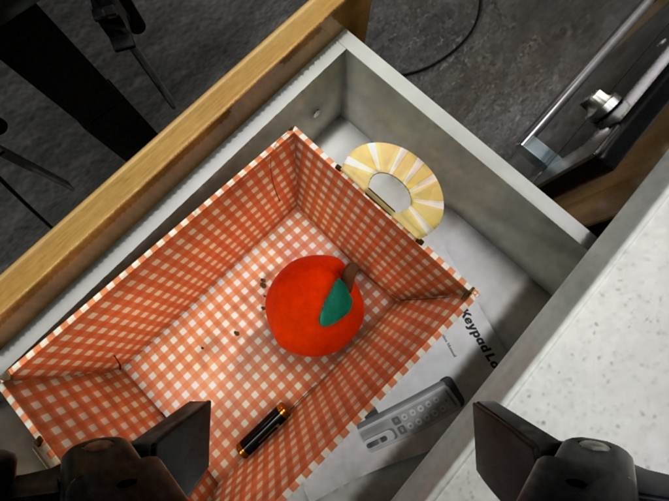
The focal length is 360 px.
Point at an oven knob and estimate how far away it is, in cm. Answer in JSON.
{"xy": [595, 113], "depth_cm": 42.8}
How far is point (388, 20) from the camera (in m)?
1.23
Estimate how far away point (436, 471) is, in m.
0.18
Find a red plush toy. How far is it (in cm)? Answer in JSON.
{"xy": [299, 323], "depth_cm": 25.4}
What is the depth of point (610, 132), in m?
0.36
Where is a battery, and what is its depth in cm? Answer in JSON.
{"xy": [276, 421], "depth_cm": 29.5}
